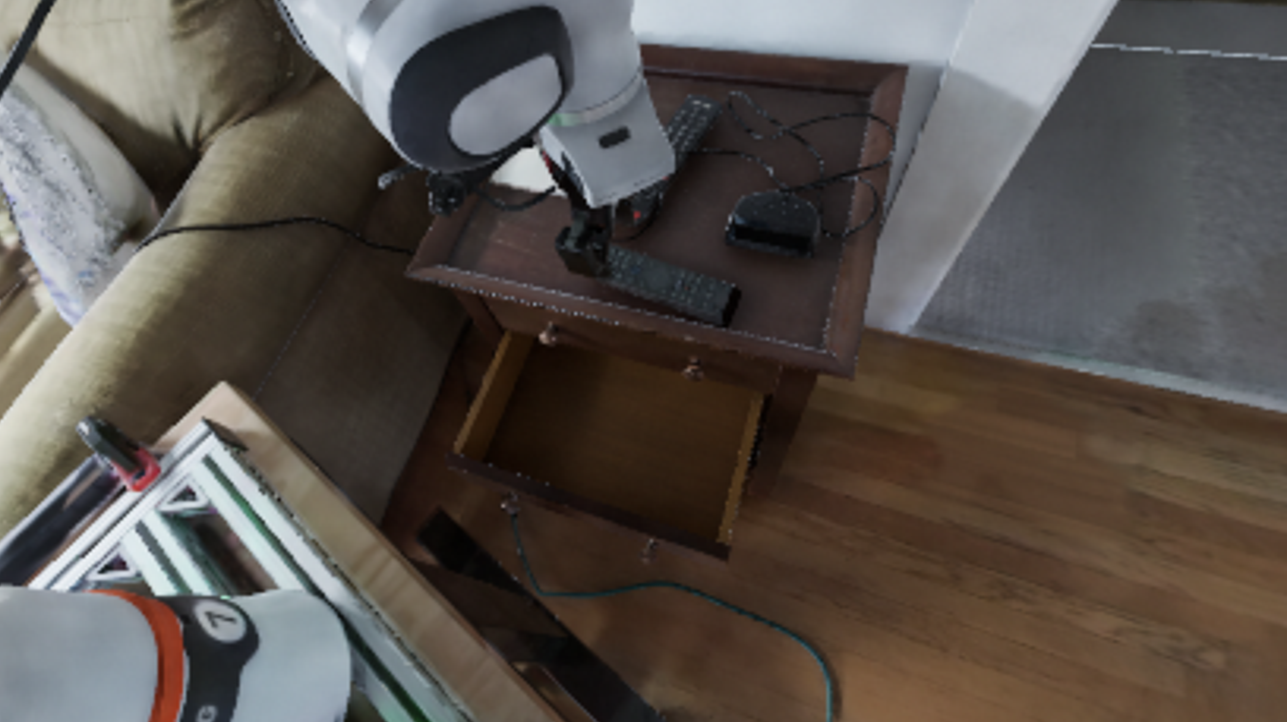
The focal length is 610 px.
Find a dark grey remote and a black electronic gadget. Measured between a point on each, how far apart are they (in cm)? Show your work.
Dark grey remote: at (720, 310), depth ≈ 63.8 cm
Black electronic gadget: at (796, 219), depth ≈ 64.4 cm
Difference across the image ≈ 12.7 cm
Depth difference = 64.4 − 63.8 = 0.6 cm
Total distance = √(difference across the image² + depth difference²) = √(12.7² + 0.6²) = 12.7 cm
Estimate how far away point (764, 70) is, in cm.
78.4
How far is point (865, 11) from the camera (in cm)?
73.3
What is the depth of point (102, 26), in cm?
89.1
